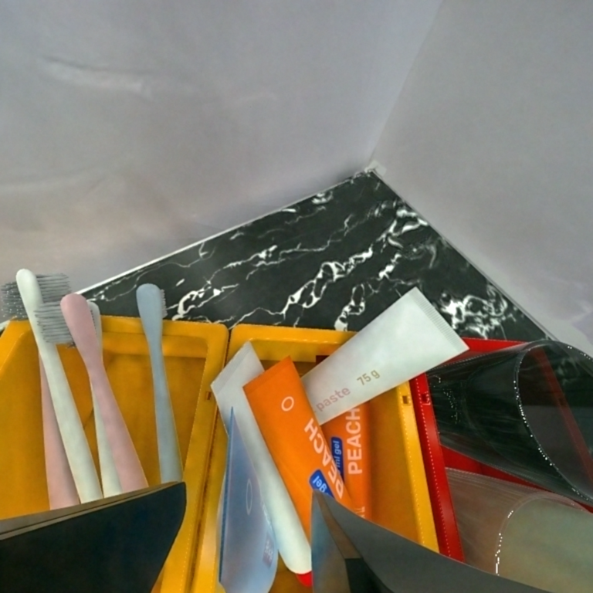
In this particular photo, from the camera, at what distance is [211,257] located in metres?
0.246

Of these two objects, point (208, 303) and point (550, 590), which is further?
point (208, 303)

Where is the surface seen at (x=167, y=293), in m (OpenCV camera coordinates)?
(-0.134, -0.003, 0.221)

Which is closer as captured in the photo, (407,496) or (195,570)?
(195,570)

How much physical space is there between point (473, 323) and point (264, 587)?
0.308 m

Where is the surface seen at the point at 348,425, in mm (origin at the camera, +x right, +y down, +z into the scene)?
(39, 95, 157)

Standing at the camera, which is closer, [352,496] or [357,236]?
[352,496]

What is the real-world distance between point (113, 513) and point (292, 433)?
3.33 inches

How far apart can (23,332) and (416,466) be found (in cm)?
23.5

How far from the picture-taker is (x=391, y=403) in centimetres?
14.2

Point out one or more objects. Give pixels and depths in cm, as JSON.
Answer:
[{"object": "white toothpaste tube", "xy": [377, 350], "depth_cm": 12.4}, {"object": "pink toothbrush", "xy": [62, 327], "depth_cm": 10.0}, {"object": "blue toothpaste tube", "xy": [243, 533], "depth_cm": 7.0}, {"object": "orange toothpaste tube", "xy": [274, 394], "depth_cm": 12.3}, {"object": "light blue toothbrush", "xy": [168, 464], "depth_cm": 13.3}]

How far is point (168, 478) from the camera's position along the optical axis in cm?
13.4

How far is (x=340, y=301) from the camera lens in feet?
0.817

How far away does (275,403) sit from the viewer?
0.120m

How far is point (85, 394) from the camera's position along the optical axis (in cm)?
16.3

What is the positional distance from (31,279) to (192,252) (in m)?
0.151

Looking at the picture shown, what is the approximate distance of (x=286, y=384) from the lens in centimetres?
13.2

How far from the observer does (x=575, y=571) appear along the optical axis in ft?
0.262
